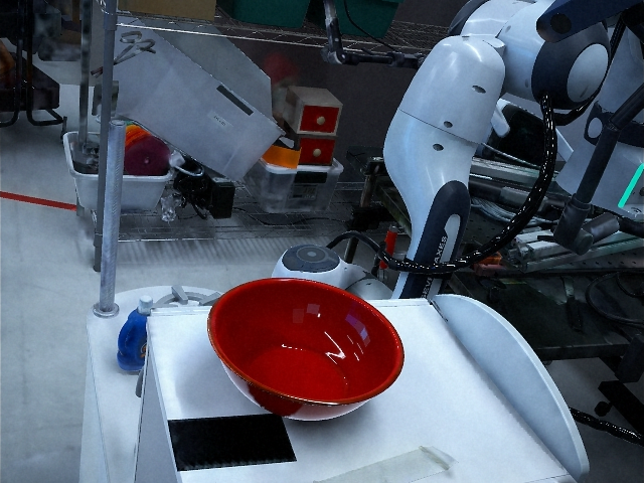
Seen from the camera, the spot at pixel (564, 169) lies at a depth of 115.1 centimetres.
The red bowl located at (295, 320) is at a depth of 61.5 centimetres.
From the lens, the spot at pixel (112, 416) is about 100.4 centimetres away.
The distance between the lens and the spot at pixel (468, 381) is 62.7 centimetres.
